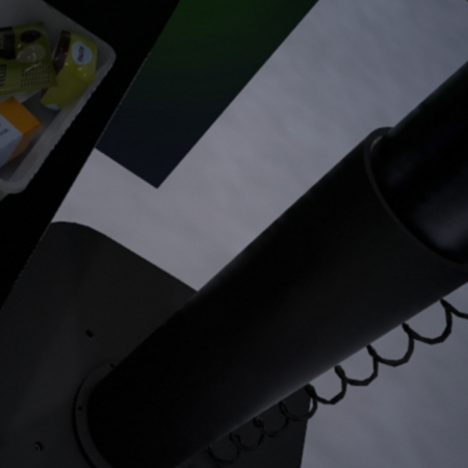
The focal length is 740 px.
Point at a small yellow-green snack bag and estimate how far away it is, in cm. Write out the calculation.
Pixel: (79, 52)
Opposite edges: (59, 109), (83, 36)
Apparent size = sqrt((83 - 59)**2 + (109 - 36)**2) = 77 px
Real size ~ 8.5 cm
Depth = focal length * real size / apparent size = 740 * 8.5 / 77 = 81.7 cm
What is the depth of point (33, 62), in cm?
75.9
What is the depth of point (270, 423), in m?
1.187
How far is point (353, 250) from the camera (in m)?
0.643
